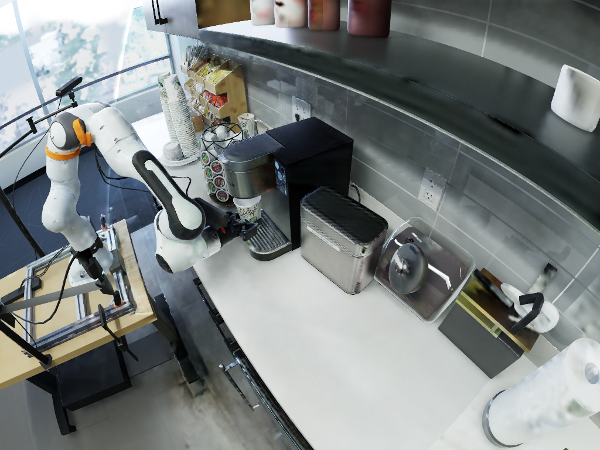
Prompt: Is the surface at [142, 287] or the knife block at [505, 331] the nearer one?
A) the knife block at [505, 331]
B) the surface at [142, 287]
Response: A

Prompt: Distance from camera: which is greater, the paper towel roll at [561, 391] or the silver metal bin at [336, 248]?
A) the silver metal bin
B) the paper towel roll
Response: A

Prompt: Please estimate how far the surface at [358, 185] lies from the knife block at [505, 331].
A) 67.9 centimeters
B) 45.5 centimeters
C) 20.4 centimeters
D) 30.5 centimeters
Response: A

